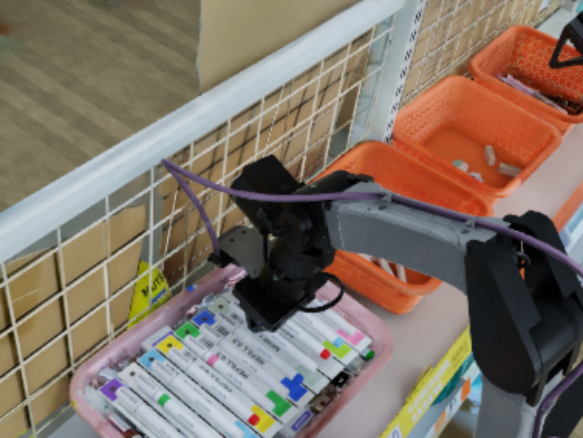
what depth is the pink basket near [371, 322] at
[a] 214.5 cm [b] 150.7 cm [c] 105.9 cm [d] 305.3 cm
[c] 105.9 cm
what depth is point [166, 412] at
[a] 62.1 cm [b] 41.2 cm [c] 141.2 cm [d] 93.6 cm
[d] 93.6 cm
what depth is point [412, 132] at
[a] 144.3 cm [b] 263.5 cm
[a] 144.3 cm
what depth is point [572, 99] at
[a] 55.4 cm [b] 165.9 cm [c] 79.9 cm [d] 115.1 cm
[b] 165.9 cm
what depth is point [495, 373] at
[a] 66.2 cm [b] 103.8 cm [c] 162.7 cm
[a] 66.2 cm
